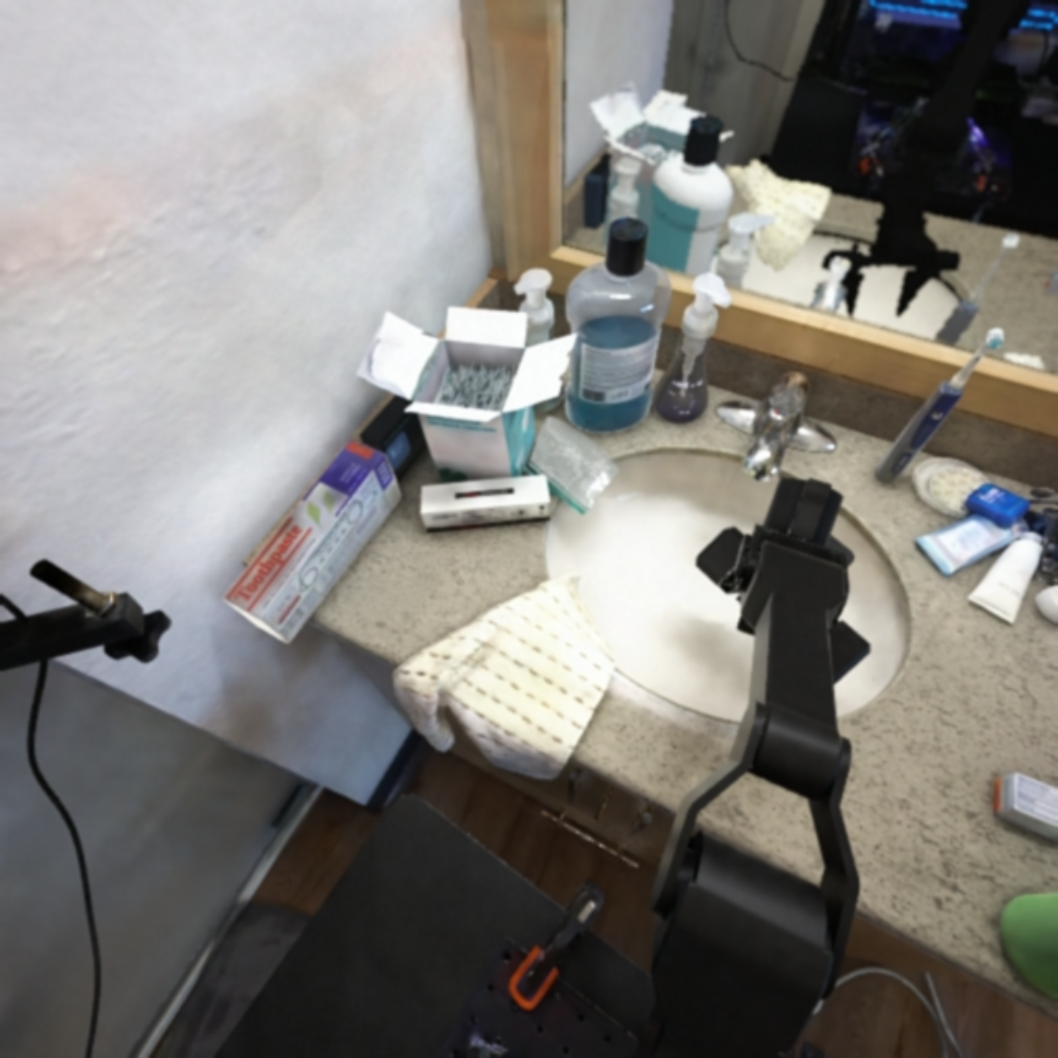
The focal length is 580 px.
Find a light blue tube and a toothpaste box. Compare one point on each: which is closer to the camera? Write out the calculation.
Light blue tube: at (987, 534), depth ~ 66.8 cm
Toothpaste box: at (311, 557), depth ~ 60.6 cm
Depths: 60.6 < 66.8
Answer: toothpaste box
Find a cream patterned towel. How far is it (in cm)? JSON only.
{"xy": [529, 676], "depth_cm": 60.3}
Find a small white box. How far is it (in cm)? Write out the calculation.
Location: (473, 508)
Edges: (421, 510), (548, 497)
Size in pixels = sqrt((548 - 421)**2 + (510 - 497)**2) = 128 px
Actual size ~ 15.2 cm
Depth = focal length * actual size / size in pixels = 580 * 15.2 / 128 = 68.9 cm
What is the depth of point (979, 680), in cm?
60.1
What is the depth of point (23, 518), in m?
0.419
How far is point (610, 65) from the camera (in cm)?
60.1
